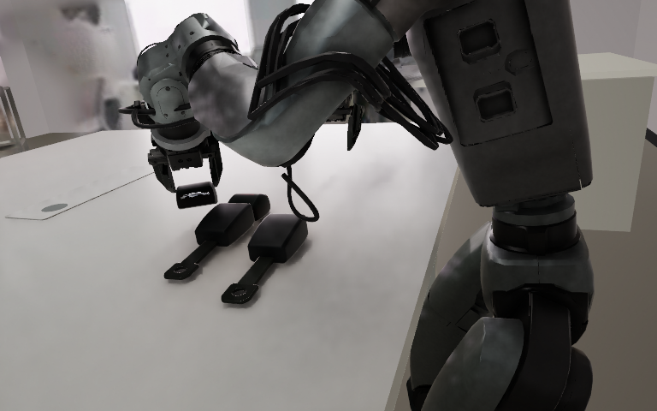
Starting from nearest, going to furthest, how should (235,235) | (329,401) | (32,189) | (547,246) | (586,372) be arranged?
1. (329,401)
2. (586,372)
3. (547,246)
4. (235,235)
5. (32,189)

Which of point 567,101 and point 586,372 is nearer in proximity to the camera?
point 567,101

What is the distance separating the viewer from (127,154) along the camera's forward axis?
3.710 feet

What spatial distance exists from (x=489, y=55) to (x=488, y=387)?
0.305m

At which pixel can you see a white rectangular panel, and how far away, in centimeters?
(84, 193), 82.1 centimeters

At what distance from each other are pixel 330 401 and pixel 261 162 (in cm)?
18.4

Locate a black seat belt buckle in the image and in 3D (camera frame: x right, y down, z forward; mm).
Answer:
(272, 239), at (-62, 37, 497)

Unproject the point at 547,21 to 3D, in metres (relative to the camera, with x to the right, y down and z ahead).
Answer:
(0.175, -0.146, 0.361)

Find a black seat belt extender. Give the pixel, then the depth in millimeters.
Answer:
(206, 191), 585 millimeters

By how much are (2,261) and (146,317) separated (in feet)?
0.938

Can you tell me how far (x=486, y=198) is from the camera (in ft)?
1.530

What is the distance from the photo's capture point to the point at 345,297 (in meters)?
0.423

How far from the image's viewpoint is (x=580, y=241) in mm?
494

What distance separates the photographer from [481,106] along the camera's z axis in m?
0.416

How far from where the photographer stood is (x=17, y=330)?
41.7 centimetres

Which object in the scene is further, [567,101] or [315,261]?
[315,261]

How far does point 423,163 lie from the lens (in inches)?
32.50

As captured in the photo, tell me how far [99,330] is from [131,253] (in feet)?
0.545

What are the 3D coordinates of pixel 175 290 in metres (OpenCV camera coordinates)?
(-0.156, 0.087, 0.463)

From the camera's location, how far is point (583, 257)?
18.31 inches
